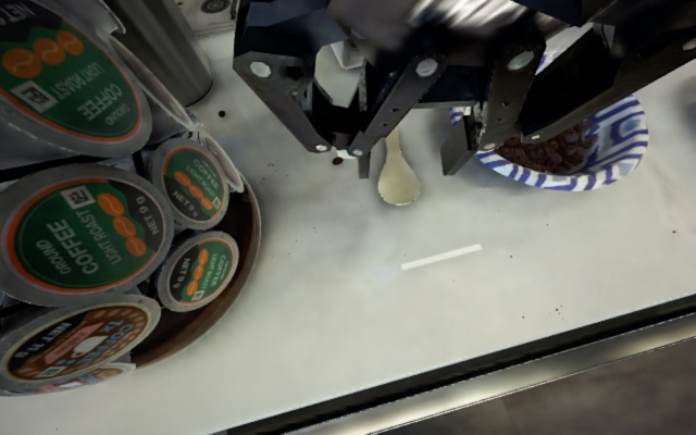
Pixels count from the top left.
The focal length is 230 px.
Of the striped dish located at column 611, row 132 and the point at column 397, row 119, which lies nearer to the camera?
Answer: the point at column 397, row 119
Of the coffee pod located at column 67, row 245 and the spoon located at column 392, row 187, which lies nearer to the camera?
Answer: the coffee pod
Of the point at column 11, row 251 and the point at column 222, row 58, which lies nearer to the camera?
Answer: the point at column 11, row 251
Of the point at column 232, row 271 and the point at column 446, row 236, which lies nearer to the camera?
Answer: the point at column 232, row 271
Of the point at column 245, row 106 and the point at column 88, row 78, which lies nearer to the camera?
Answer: the point at column 88, row 78
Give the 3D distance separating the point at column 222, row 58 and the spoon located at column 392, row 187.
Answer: 30.0cm
